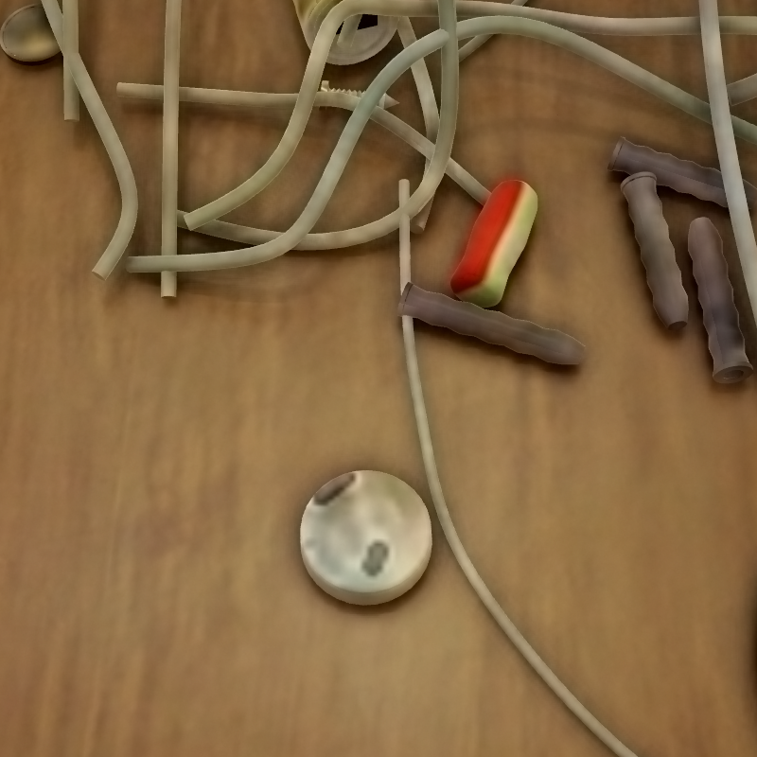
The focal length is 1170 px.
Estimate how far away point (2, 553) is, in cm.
24.1
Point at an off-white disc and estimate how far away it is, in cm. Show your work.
Pixel: (348, 531)
Endpoints: (361, 470), (370, 604)
Span in the image = sqrt((370 - 361)**2 + (604 - 470)**2) = 134 px
True span ~ 2.6 cm
Distance from the camera = focal length * true span / span in the image = 1170 * 2.6 / 134 = 22.7 cm
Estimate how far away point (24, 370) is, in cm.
25.8
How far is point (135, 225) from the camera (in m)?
0.270
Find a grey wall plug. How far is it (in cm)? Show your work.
Pixel: (717, 322)
Endpoints: (696, 218), (735, 382)
Span in the image = sqrt((735 - 696)**2 + (382 - 218)**2) = 169 px
True span ~ 3.7 cm
Distance from the camera = focal length * true span / span in the image = 1170 * 3.7 / 169 = 25.6 cm
